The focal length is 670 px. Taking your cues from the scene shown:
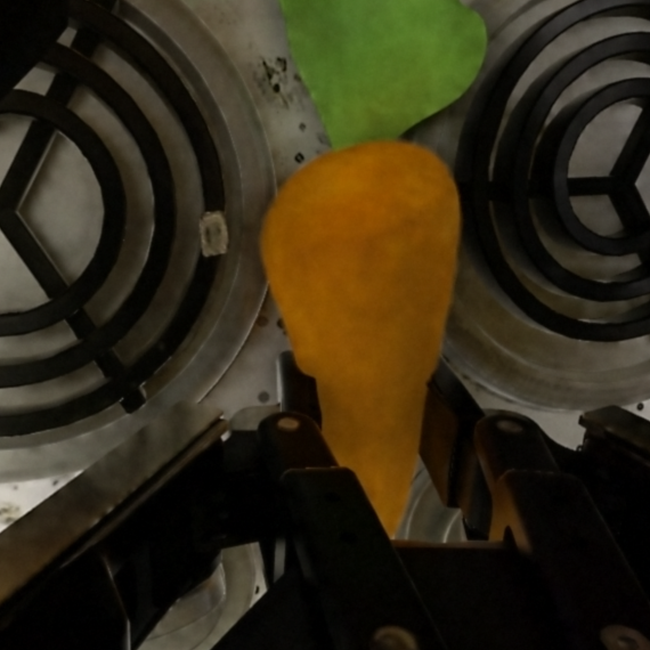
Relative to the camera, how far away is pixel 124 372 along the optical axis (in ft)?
0.50

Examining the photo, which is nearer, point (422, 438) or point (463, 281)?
point (422, 438)

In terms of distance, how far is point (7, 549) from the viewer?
0.273ft

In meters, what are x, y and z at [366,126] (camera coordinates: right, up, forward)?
(0.009, 0.045, 0.153)

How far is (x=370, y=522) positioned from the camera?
9.4 centimetres

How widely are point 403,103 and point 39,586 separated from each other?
0.413 feet

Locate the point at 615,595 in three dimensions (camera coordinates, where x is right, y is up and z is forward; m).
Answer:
(0.034, -0.032, 0.085)

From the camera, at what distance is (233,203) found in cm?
16.8

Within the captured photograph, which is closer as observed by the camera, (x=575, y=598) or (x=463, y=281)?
(x=575, y=598)

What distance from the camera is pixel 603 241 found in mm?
191

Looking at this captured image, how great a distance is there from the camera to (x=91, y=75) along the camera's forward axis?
143 mm

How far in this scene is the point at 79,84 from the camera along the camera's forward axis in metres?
0.15

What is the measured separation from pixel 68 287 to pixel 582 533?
0.370 feet

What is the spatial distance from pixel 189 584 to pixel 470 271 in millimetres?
118

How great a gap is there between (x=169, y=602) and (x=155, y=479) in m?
0.02

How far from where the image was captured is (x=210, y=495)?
0.389 feet

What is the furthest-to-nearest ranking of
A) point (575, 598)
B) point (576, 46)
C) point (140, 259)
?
point (576, 46)
point (140, 259)
point (575, 598)
